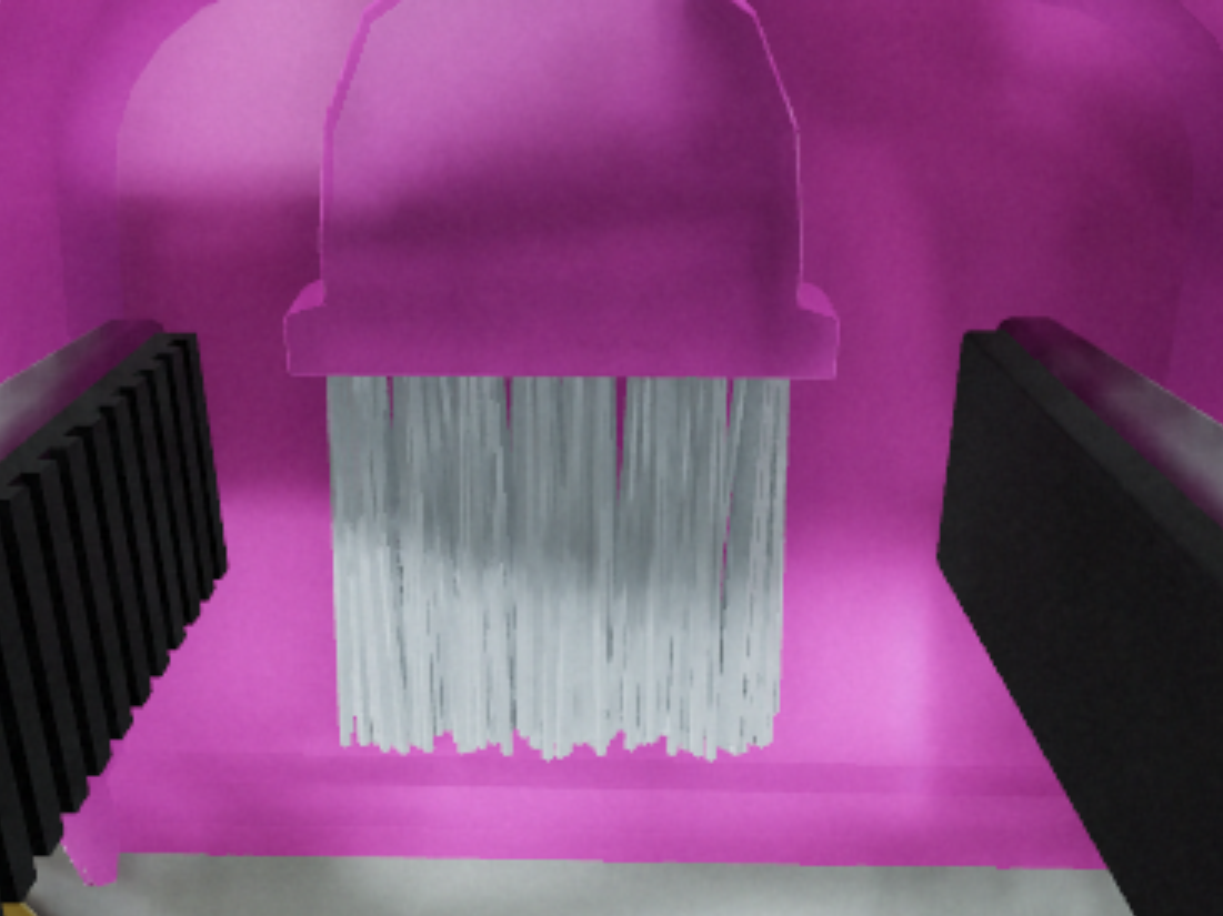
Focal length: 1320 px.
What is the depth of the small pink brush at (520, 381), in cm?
12.6
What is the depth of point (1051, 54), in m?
0.12
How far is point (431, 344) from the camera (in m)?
0.12
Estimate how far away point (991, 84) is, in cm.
12.7
